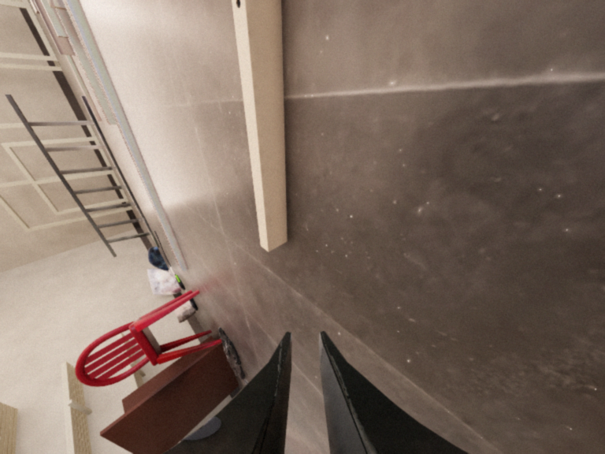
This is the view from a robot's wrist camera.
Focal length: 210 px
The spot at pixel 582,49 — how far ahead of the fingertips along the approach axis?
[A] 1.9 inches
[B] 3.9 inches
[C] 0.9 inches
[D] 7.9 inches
[A] 1.9 inches
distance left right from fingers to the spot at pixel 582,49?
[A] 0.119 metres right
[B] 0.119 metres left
[A] 0.119 metres right
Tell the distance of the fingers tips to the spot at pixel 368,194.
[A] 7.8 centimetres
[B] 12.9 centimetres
[B] 12.9 centimetres
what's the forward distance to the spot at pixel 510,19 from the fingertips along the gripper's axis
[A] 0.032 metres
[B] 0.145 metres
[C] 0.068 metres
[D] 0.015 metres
[C] 0.068 metres
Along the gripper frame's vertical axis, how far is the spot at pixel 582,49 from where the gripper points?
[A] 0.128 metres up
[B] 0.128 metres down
[A] 0.128 metres up
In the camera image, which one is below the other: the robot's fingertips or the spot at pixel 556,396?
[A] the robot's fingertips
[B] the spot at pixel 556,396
[B] the spot at pixel 556,396
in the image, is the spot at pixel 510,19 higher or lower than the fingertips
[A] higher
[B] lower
[A] higher
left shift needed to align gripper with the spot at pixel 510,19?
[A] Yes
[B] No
[B] No
